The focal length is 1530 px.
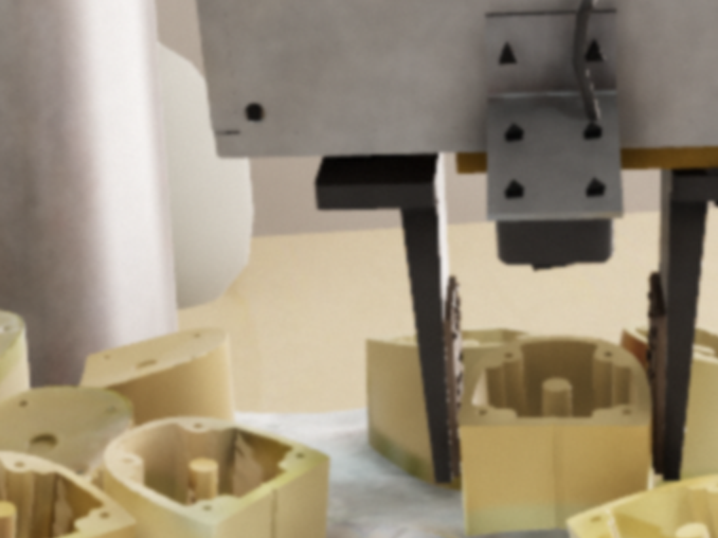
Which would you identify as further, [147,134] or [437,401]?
[147,134]

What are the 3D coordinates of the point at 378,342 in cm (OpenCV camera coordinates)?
(0.6, 2.2, 45.6)

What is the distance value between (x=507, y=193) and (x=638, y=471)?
0.099 m

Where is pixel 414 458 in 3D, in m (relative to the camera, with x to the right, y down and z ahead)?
(0.016, 0.055, 0.444)

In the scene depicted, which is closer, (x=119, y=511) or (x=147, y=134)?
(x=119, y=511)

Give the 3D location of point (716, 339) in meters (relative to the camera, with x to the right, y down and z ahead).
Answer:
(0.111, 0.022, 0.470)

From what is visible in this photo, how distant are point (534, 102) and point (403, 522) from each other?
144mm

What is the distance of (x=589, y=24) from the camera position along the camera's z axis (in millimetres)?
316

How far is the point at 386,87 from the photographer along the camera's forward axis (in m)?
0.329

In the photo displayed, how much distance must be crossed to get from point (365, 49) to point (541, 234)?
5.5 cm

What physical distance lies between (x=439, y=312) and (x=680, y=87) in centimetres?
7.9

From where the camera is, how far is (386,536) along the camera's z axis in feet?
1.293

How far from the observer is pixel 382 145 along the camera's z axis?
1.097 ft

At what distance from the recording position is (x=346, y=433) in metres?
0.486

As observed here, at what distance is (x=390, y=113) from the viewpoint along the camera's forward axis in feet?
1.086

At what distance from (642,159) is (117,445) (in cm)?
14.7

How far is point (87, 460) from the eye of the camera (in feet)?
1.289

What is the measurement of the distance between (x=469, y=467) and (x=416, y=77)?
103 millimetres

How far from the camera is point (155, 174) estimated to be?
2.501ft

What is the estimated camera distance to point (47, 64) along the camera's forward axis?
70.1 cm
